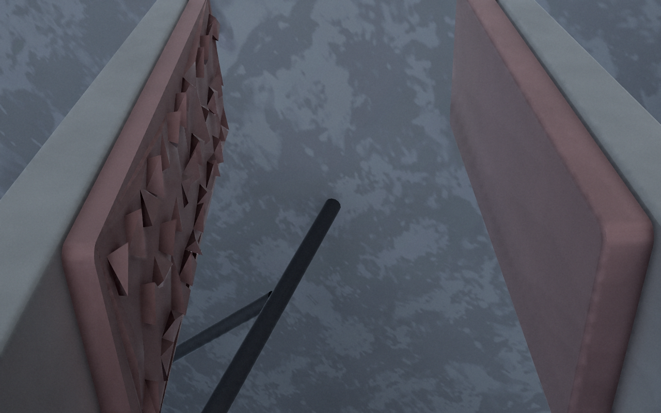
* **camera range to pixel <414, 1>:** 0.88 m
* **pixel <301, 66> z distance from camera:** 0.97 m
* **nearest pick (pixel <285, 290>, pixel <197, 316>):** pixel <285, 290>
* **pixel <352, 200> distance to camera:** 1.06 m
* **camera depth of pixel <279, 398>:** 1.34 m
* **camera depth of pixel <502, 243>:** 0.07 m
